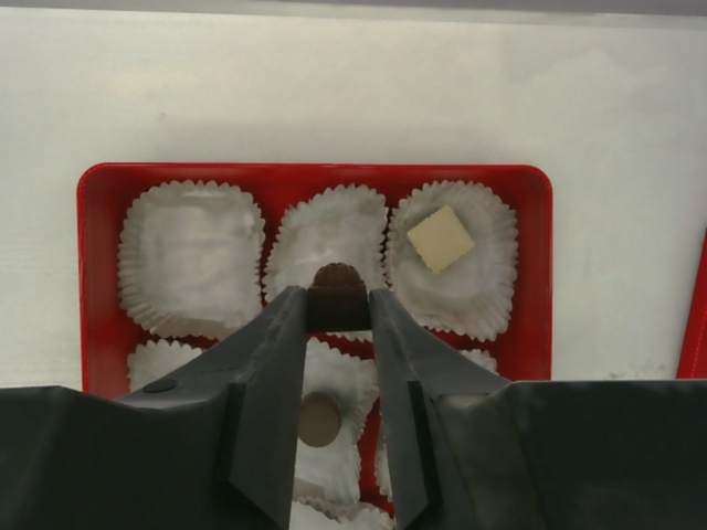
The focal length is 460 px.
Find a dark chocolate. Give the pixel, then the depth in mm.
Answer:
(329, 295), 142 mm

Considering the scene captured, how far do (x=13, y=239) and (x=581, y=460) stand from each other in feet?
0.94

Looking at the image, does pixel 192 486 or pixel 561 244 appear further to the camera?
pixel 561 244

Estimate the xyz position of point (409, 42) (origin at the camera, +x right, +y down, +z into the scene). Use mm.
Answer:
(31, -124, 254)

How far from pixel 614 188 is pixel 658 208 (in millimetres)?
30

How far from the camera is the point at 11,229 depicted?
239 millimetres

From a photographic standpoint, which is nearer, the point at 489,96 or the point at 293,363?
the point at 293,363

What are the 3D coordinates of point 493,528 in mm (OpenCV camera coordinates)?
(13, 25, 43)

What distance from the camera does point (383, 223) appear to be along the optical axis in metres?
0.23

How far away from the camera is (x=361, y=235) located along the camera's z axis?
0.25 meters

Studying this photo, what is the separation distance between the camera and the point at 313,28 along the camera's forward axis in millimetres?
249

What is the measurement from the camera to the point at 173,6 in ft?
0.85

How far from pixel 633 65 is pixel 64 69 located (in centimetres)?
31.7

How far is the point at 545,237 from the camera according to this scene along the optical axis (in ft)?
0.67

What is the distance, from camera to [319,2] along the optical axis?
10.42 inches

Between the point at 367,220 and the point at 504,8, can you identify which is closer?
the point at 367,220

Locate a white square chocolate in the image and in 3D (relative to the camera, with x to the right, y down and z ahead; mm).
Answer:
(442,229), at (47, -19, 241)

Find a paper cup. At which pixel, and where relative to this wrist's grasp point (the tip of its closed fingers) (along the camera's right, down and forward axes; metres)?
[187,229], offset (-0.084, -0.024, 0.100)

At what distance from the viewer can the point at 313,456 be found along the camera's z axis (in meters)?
0.26

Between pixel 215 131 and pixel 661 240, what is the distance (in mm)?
265
